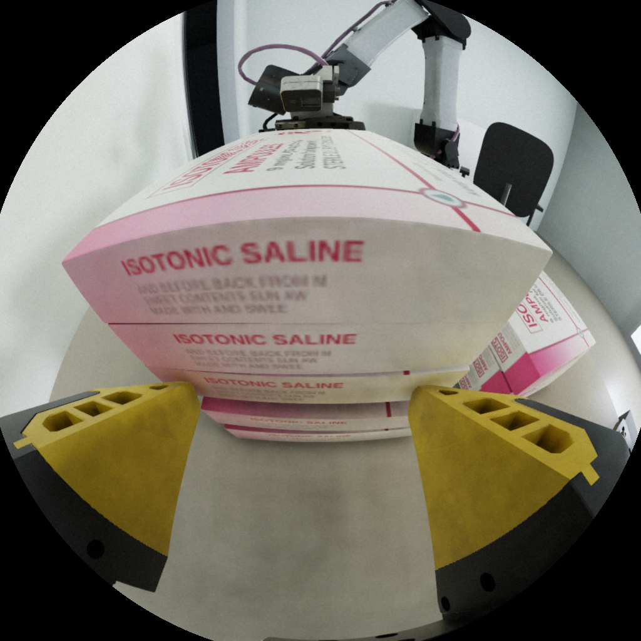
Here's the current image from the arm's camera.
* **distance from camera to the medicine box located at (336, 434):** 0.113 m
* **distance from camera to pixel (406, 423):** 0.107 m
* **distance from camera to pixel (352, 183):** 0.040 m
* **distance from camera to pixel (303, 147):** 0.075 m
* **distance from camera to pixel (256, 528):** 0.092 m
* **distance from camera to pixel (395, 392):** 0.075 m
